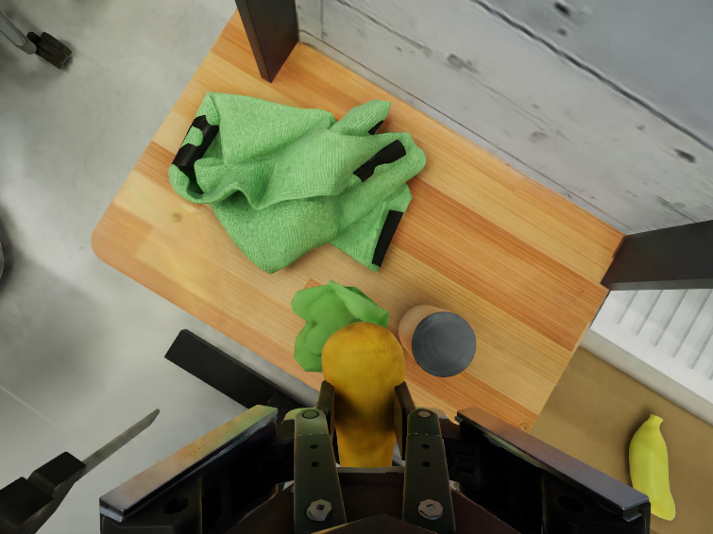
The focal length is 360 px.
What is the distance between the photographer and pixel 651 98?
18.4 centimetres

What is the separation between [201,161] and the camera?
0.277 m

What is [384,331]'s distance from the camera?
179mm

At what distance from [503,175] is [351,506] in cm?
28.3

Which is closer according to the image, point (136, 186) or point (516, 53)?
point (516, 53)

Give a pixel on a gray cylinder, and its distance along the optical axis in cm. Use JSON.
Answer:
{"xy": [436, 352], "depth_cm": 23.8}

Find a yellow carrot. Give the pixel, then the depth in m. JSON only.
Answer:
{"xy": [339, 325], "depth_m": 0.202}

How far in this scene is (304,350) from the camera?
0.669ft

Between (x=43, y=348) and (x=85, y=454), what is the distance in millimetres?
267

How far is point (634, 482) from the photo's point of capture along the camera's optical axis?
0.368 meters

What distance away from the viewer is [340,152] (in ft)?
0.809

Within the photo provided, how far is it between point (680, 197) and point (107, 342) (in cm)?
103.9

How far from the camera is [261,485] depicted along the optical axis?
0.128 m

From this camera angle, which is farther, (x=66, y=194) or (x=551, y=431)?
(x=66, y=194)

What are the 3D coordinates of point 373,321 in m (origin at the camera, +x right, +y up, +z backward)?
(0.009, -0.028, -0.188)

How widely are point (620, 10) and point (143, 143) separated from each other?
97.5 centimetres

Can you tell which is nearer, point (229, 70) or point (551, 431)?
point (229, 70)

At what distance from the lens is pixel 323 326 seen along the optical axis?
202 mm

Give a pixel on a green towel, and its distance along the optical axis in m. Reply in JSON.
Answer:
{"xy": [354, 196], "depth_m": 0.285}

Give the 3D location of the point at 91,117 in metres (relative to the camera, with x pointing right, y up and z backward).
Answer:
(-0.646, 0.365, -0.872)
